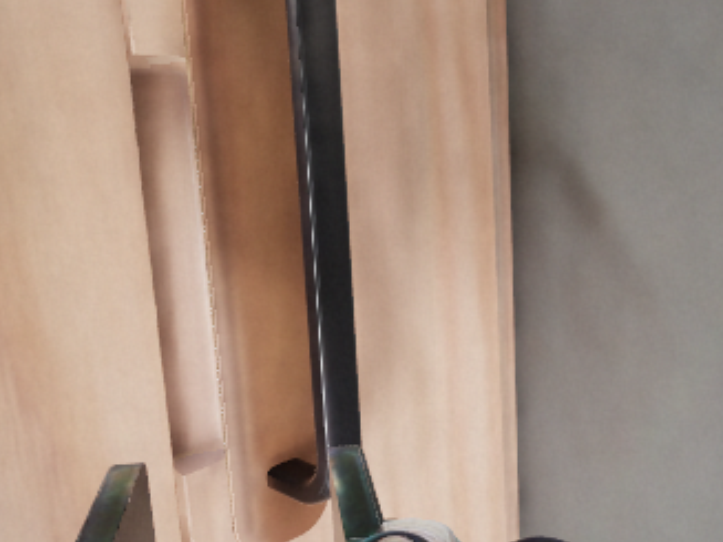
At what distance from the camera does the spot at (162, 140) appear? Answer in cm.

Roughly 22.4 cm.

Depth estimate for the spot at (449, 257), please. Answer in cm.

Close to 30.2 cm.

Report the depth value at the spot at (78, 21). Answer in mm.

197 mm.

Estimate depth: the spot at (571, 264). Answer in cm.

Around 31.4 cm.

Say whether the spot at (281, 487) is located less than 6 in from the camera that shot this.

no

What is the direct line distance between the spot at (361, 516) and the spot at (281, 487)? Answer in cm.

They're about 12.0 cm apart.

